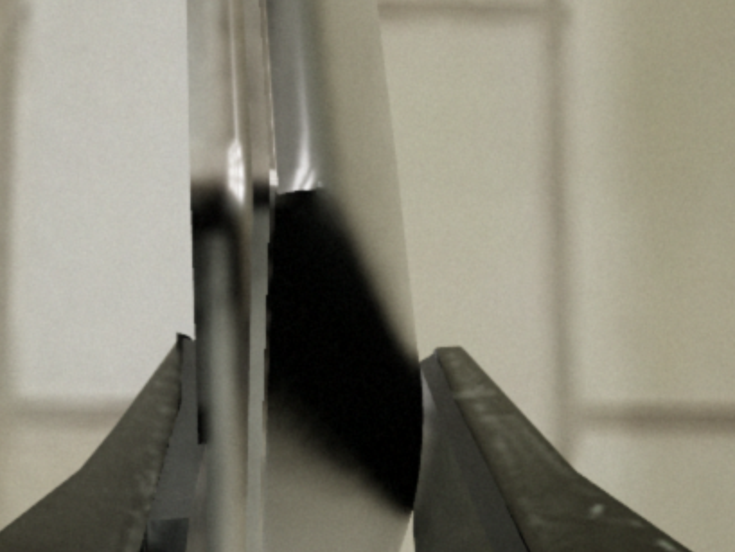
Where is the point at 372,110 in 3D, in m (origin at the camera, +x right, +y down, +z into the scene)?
(0.000, -0.014, 0.126)

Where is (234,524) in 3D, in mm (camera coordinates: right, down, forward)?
(-11, 21, 126)

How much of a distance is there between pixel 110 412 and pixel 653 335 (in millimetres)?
142

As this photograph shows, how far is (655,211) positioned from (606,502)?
11.80 inches

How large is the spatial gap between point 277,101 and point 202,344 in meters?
0.018

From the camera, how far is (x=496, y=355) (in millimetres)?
389

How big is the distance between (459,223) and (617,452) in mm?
72

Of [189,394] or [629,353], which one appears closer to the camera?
[189,394]

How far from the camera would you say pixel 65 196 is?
38.0 cm

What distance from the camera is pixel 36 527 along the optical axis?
101 mm

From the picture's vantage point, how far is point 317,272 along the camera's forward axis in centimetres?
10.6

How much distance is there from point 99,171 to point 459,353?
0.819ft

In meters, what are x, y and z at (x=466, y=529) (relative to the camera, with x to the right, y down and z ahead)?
(0.007, 0.019, 0.114)

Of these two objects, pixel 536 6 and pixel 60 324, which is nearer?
pixel 60 324

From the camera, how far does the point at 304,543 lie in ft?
0.465

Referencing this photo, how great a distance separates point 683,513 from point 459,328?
0.245 ft

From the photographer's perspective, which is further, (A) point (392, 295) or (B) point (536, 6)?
(B) point (536, 6)

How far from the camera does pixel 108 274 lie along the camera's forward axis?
37.9 centimetres

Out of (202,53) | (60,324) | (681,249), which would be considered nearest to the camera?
(202,53)

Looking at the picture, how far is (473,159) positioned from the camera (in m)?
0.396

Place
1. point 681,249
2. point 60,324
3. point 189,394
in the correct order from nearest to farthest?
point 189,394
point 60,324
point 681,249

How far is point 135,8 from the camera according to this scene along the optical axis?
0.390 metres

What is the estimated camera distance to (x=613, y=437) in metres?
0.389
